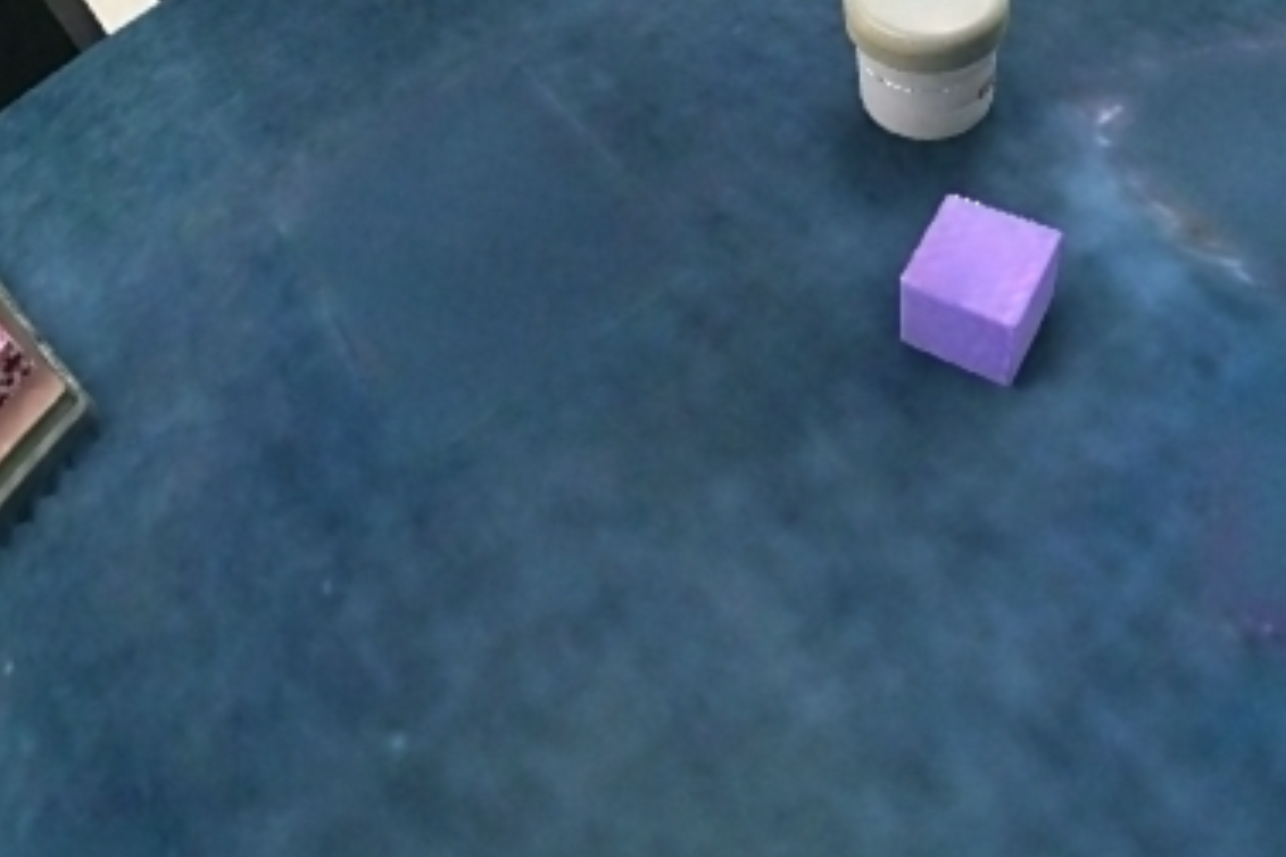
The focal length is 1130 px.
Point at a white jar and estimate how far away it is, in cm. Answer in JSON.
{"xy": [943, 107], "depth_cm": 37.1}
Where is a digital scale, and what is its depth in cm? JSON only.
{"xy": [15, 452], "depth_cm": 34.6}
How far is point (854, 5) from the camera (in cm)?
35.7
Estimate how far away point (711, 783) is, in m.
0.28
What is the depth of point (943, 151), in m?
0.38
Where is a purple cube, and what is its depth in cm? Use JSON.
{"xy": [960, 268], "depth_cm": 31.5}
